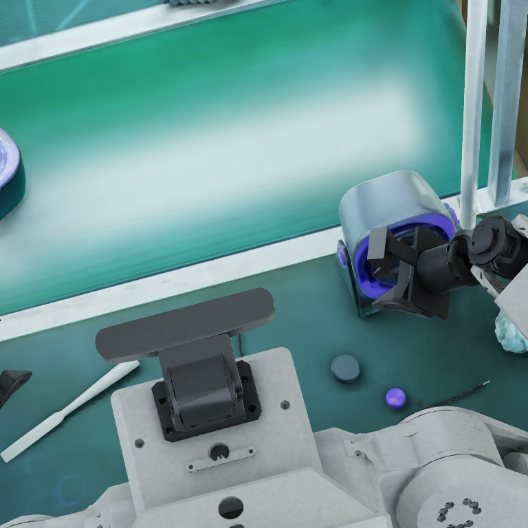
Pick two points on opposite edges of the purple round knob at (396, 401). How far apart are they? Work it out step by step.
Real span ≈ 2.8 cm
Edge pixels: (396, 388), (396, 409)
Span in pixels = 409 - 388 = 21 px
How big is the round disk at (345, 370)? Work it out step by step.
Real span ≈ 4.0 cm
Edge pixels: (345, 354), (345, 383)
Span in pixels = 383 - 354 = 29 px
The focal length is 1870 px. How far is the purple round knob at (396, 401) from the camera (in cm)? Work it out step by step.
Distance from the camera = focal length * real span / span in pixels = 1870 * 2.8 / 21 = 249.3 cm
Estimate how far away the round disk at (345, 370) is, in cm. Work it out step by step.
Distance from the camera = focal length * real span / span in pixels = 1870 * 4.0 / 29 = 257.9 cm
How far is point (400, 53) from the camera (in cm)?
282.0
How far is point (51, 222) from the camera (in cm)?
275.2
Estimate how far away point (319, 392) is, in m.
2.592
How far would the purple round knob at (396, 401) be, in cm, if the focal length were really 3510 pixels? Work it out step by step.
Distance from the camera = focal length * real span / span in pixels = 3510 * 2.8 / 21 = 468.0 cm
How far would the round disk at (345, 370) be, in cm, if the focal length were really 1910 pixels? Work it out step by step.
Distance from the camera = focal length * real span / span in pixels = 1910 * 4.0 / 29 = 263.4 cm
